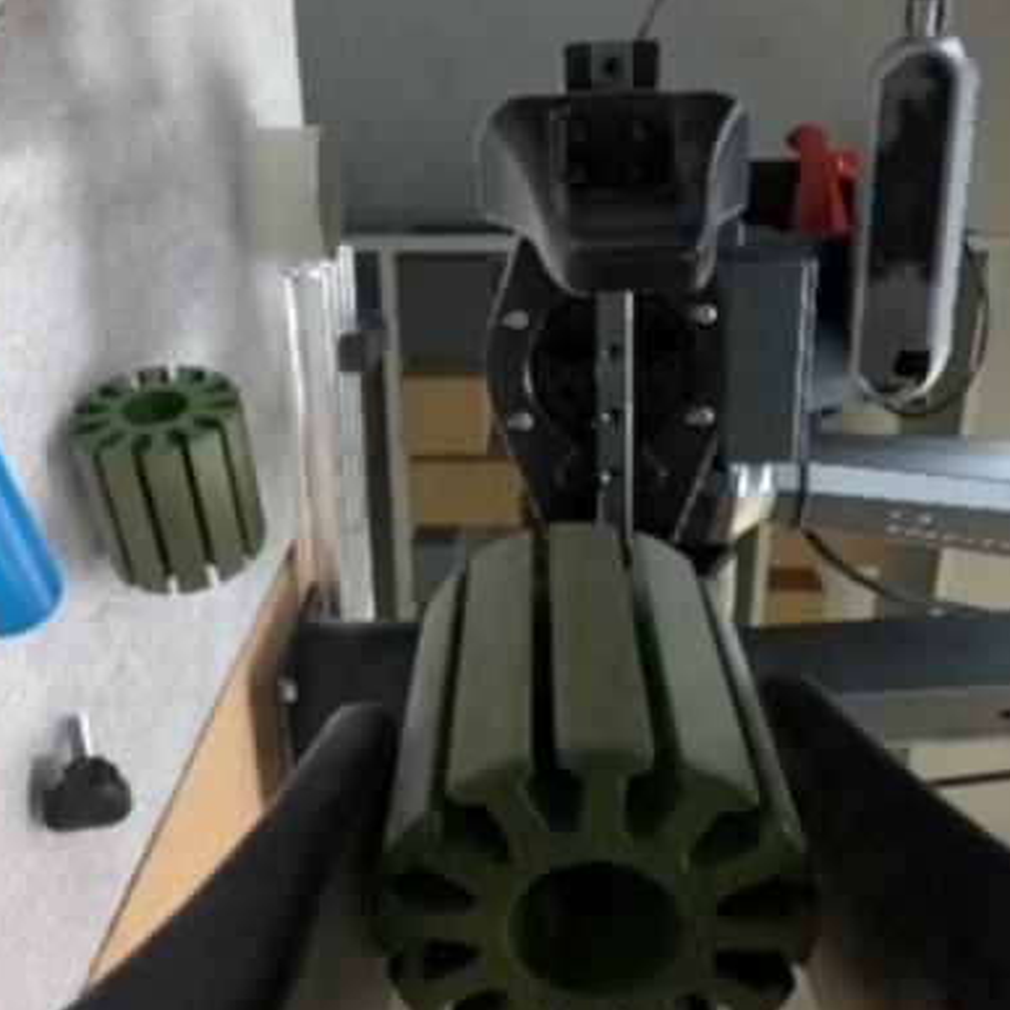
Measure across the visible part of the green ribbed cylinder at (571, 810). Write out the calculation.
True size: about 3.8 cm
Endpoints: (377, 876), (771, 744)
Size in the image = sqrt((771 - 377)^2 + (876 - 744)^2) = 416 px
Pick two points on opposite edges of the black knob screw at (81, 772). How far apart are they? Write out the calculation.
True size: about 2.6 cm
Endpoints: (74, 717), (90, 829)
Size in the image = sqrt((90 - 74)^2 + (829 - 717)^2) = 113 px
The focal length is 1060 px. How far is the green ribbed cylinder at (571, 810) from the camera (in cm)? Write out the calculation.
Distance from the camera = focal length * true size / size in the image = 1060 * 3.8 / 416 = 9.7 cm
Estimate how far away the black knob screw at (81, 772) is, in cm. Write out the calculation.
Distance from the camera = focal length * true size / size in the image = 1060 * 2.6 / 113 = 24.4 cm
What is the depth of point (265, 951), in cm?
7.6
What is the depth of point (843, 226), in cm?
29.6
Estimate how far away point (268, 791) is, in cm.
45.5
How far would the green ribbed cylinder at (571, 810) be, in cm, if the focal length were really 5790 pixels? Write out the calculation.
Distance from the camera = focal length * true size / size in the image = 5790 * 3.8 / 416 = 52.9 cm
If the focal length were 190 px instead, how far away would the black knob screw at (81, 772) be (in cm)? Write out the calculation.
Distance from the camera = focal length * true size / size in the image = 190 * 2.6 / 113 = 4.4 cm
